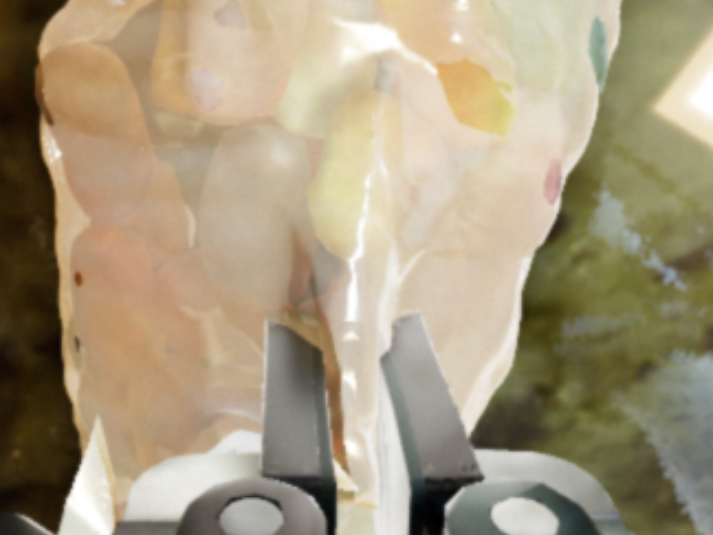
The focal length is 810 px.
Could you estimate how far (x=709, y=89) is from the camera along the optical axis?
11.7 centimetres

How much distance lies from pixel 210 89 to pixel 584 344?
0.07 m

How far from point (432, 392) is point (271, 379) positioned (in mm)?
17

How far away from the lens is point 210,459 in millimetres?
80

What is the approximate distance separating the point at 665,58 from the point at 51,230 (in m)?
0.09

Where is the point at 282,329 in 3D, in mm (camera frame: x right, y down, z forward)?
(-9, 7, 98)

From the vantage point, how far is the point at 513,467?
8.1 cm

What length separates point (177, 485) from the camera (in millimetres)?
76

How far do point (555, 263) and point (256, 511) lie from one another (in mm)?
76

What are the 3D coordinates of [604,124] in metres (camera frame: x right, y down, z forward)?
(0.035, -0.020, 0.119)

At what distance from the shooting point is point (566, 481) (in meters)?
0.08

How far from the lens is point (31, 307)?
12.9 cm

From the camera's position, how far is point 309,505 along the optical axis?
0.214ft

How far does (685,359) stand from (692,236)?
0.068 feet

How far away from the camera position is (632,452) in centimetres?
14.0

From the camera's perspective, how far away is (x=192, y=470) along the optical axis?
78mm

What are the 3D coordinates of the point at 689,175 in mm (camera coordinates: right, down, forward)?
(48, -13, 122)

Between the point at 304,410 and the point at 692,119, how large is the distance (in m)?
0.07
